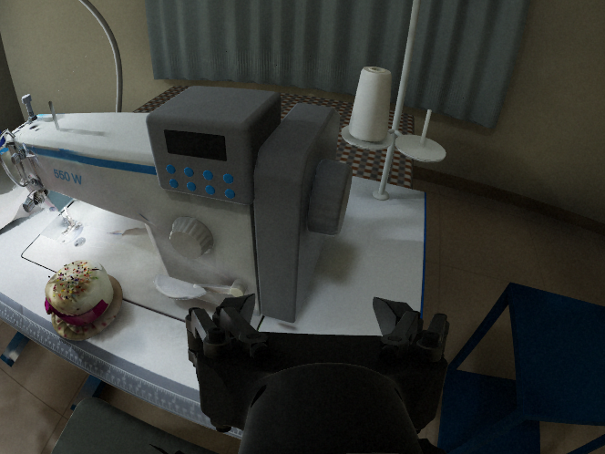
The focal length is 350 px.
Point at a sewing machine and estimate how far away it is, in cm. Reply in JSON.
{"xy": [177, 149], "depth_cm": 28.1}
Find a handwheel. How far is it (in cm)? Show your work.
Pixel: (335, 201)
Opposite edges: (321, 234), (335, 161)
Size in pixels = √((335 - 321)² + (234 - 161)²) = 74 px
Physical size ≈ 7.3 cm
Depth = focal length × physical size / size in pixels = 350 × 7.3 / 74 = 34.5 cm
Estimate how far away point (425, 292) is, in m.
1.480
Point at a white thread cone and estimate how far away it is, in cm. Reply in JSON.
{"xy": [377, 107], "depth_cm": 45.1}
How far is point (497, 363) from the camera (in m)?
1.222
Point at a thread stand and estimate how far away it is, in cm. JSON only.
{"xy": [412, 145], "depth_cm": 50.0}
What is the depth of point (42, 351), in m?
1.157
